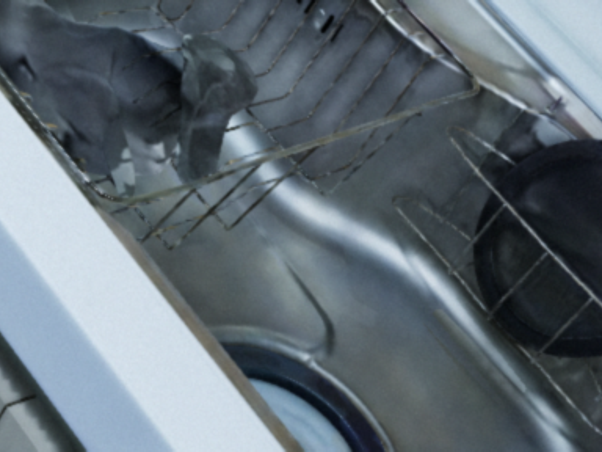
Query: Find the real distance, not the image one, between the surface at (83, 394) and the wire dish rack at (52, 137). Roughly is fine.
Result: 16 cm
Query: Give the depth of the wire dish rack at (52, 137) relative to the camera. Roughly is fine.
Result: 76 cm
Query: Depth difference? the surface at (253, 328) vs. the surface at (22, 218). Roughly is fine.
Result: 35 cm
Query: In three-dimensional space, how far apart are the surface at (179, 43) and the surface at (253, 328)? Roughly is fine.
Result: 27 cm
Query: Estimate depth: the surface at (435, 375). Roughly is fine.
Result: 110 cm
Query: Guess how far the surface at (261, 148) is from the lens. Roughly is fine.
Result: 115 cm
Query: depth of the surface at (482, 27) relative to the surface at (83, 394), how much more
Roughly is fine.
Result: 45 cm
